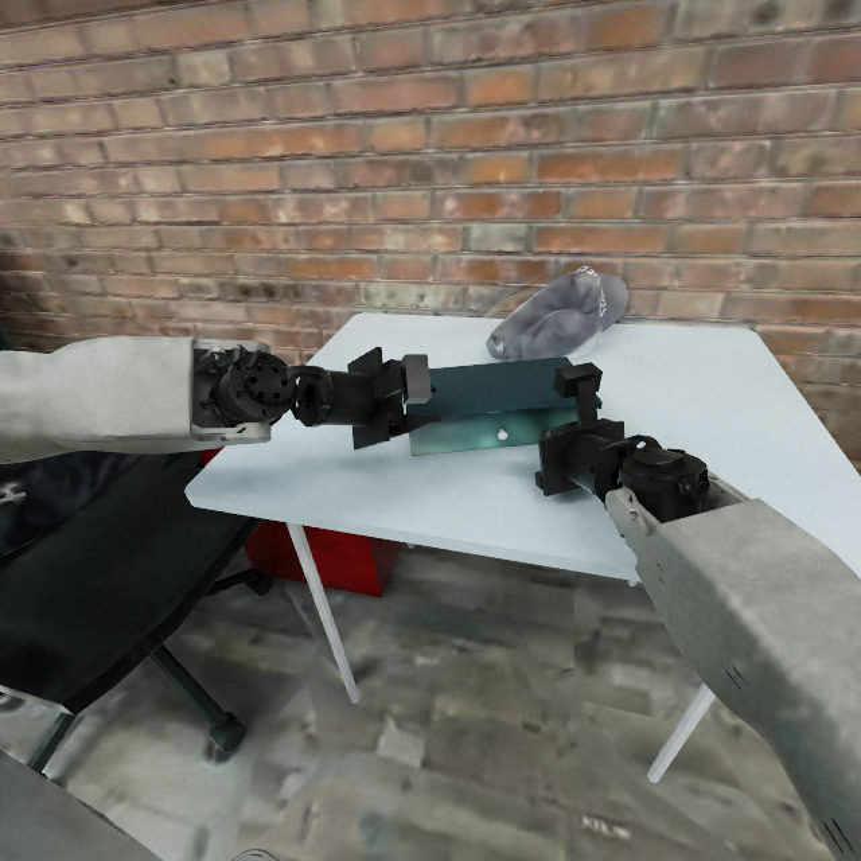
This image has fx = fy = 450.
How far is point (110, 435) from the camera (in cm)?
36.6
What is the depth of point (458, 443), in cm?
59.8
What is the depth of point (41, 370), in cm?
37.8
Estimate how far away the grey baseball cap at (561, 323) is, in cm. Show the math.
Physical size ≈ 14.4 cm
Edge pixels: (538, 292), (585, 356)
Apparent size = √((585 - 538)² + (356 - 292)²) = 79 px
Depth = focal length × physical size / apparent size = 450 × 14.4 / 79 = 82.0 cm
